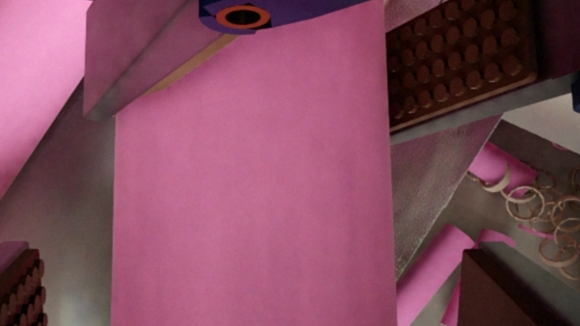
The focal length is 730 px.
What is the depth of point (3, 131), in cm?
29.6
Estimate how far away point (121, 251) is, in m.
0.126
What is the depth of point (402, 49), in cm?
14.5
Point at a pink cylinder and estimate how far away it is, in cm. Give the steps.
Pixel: (438, 250)
Opposite edges: (412, 264), (440, 287)
Apparent span = sqrt((440 - 412)^2 + (287 - 264)^2) = 36 px
True span ≈ 5.2 cm
Distance from the camera = focal length * true span / apparent span = 730 * 5.2 / 36 = 105.4 cm
